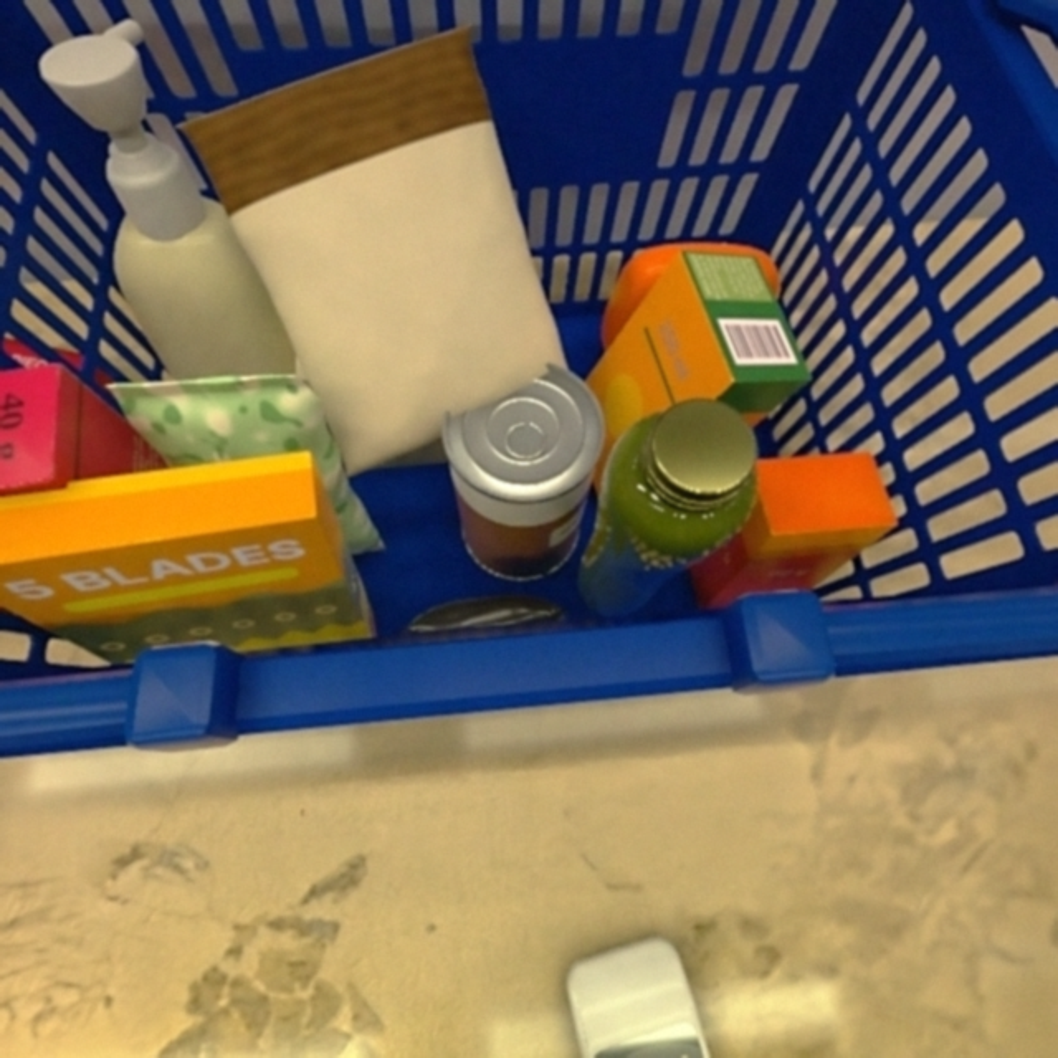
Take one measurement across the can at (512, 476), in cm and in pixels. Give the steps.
Physical size ≈ 6.5 cm
Edge pixels: (455, 489), (598, 458)
Size in pixels = √((598 − 455)² + (489 − 458)²) = 146 px
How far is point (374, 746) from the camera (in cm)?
31.8
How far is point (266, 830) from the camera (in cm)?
30.3
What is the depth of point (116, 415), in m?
0.225
